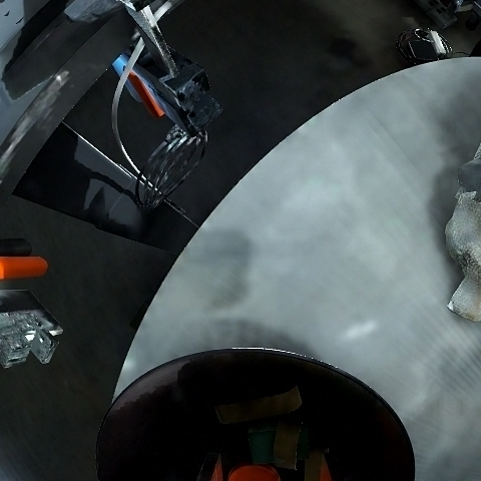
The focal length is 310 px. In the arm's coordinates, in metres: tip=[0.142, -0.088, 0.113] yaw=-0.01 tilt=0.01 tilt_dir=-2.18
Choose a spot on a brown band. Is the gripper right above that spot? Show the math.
Brown band: at (282, 444)
Where the gripper would land: (271, 448)
Gap right in the picture ≈ 0.006 m
Gap up in the picture ≈ 0.005 m
Picture right, in the arm's axes = (cos(yaw), sin(yaw)) = (cos(-0.01), sin(-0.01)) = (1.000, -0.010)
Picture up, in the arm's axes = (-sin(yaw), cos(yaw)) = (0.010, 1.000)
Move = gap right · picture right + gap up · picture up = 0.006 · (1.000, -0.010) + 0.005 · (0.010, 1.000) = (0.006, 0.005) m
Goal = tip + move = (0.142, -0.088) + (0.006, 0.005) = (0.148, -0.083) m
Length of the move = √(0.006² + 0.005²) = 0.008 m
Lined up (within 0.02 m)? 0.008 < 0.02, so yes
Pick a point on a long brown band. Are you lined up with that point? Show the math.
Long brown band: at (241, 404)
Where the gripper would land: (271, 448)
Gap right in the picture ≈ -0.017 m
Gap up in the picture ≈ 0.025 m
Picture right, in the arm's axes = (cos(yaw), sin(yaw)) = (cos(-0.01), sin(-0.01)) = (1.000, -0.010)
Picture up, in the arm's axes = (-sin(yaw), cos(yaw)) = (0.010, 1.000)
Move = gap right · picture right + gap up · picture up = -0.017 · (1.000, -0.010) + 0.025 · (0.010, 1.000) = (-0.017, 0.025) m
Goal = tip + move = (0.142, -0.088) + (-0.017, 0.025) = (0.125, -0.063) m
Length of the move = √((-0.017)² + 0.025²) = 0.030 m
Lined up (within 0.02 m)? 0.030 ≥ 0.02, so no
